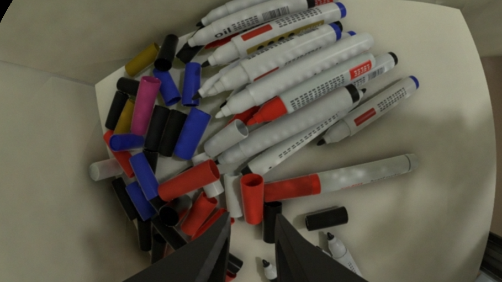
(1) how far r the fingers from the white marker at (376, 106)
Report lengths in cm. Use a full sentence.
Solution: The straight-line distance between the gripper tips and the white marker at (376, 106) is 13.8 centimeters.
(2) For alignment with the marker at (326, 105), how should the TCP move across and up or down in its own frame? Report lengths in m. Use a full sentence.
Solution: The sideways and vertical offset from the gripper's axis to the marker at (326, 105) is 0.053 meters to the right and 0.057 meters up.
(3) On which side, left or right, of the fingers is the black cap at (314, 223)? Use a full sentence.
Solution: Compared with the jaws, the black cap at (314, 223) is off to the right.
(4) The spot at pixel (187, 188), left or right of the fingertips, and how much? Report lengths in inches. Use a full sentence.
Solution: The side offset from the fingertips to the spot at pixel (187, 188) works out to 1.9 inches to the left.
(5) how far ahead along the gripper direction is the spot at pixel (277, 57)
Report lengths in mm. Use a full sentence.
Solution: Along the gripper's pointing direction, the spot at pixel (277, 57) lies ahead of the fingertips by 57 millimeters.
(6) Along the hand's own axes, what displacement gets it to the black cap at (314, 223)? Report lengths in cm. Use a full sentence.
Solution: The TCP reaches the black cap at (314, 223) after a tool-frame translation of 5.1 centimeters to the right, 4.0 centimeters down and 3.7 centimeters forward.
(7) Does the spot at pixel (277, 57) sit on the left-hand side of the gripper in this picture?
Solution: No
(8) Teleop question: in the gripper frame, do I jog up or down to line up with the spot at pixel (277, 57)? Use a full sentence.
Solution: For pointing at the spot at pixel (277, 57), the required vertical shift in the gripper frame is up.
